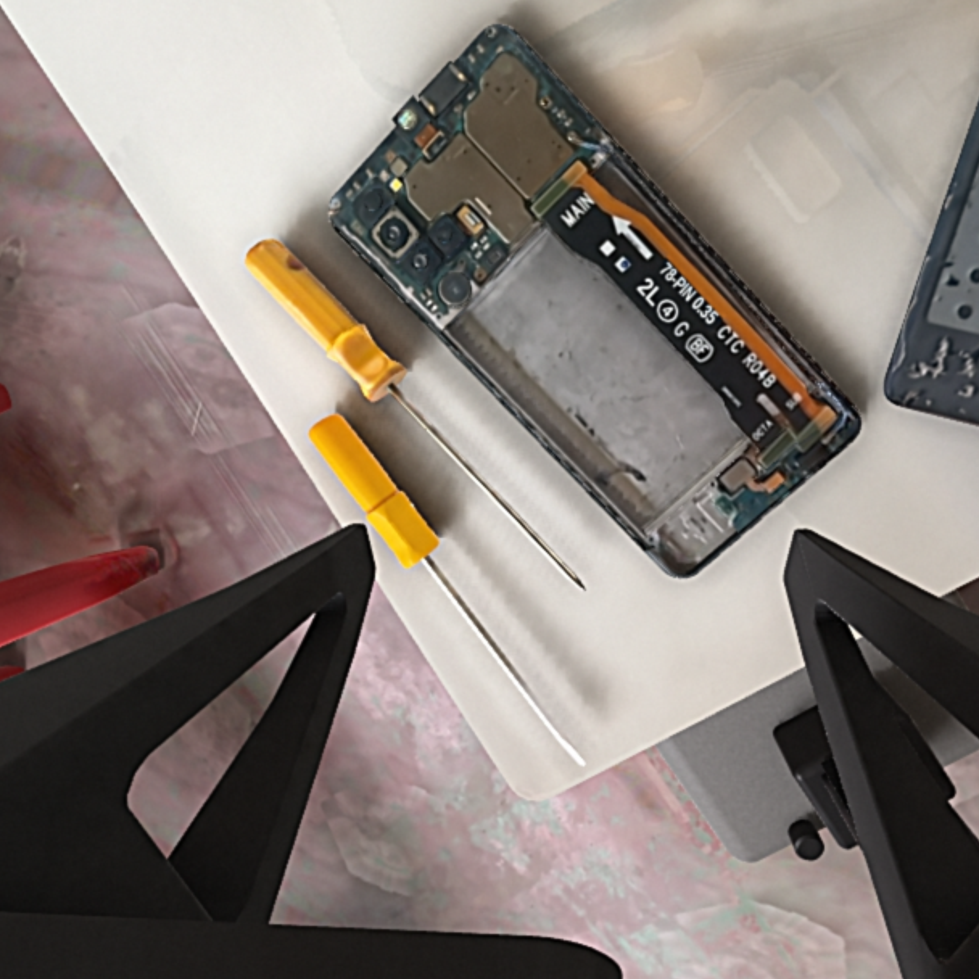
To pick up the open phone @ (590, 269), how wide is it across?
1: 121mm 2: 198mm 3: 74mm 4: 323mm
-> 3
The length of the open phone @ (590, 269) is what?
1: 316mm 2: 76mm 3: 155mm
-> 3
